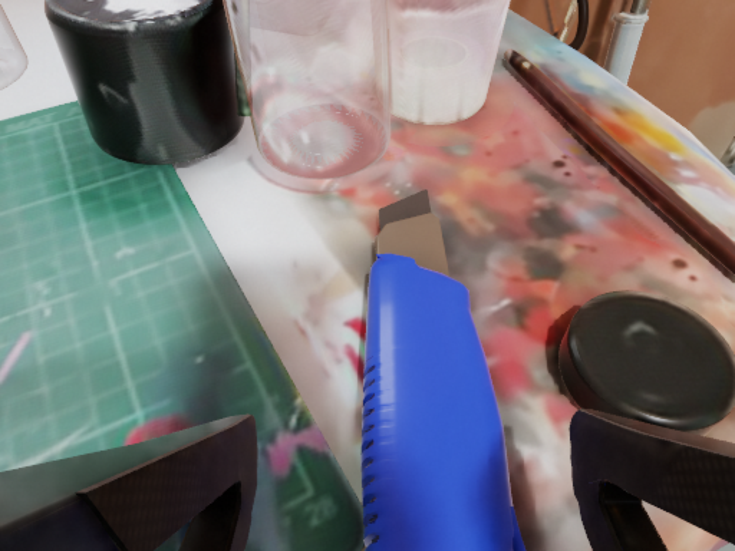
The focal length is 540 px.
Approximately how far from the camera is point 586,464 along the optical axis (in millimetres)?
98

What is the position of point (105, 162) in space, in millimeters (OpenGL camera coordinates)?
(-101, 43, -208)

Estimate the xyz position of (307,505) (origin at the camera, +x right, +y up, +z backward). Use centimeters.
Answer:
(-1.4, -5.3, -12.4)

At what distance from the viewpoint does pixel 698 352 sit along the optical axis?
0.453 feet

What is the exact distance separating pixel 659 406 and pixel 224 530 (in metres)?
0.101

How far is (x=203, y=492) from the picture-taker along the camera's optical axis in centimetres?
7.3

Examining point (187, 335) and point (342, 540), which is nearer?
point (342, 540)

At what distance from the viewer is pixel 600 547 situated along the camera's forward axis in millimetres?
91

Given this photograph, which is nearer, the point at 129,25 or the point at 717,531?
the point at 717,531

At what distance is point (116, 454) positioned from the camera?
0.064 m

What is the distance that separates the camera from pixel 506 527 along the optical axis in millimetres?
110

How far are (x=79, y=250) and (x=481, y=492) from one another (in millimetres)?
145

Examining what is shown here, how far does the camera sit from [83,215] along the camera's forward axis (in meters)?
0.189

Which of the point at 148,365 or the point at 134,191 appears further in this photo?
the point at 134,191

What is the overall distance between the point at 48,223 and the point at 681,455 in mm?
195

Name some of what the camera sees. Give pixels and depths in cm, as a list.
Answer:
- blue utility knife (422,479): 11.5 cm
- brown paintbrush (576,119): 21.7 cm
- pole (618,53): 60.1 cm

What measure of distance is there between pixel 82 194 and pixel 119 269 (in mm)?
44

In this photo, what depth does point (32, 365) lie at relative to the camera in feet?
0.489
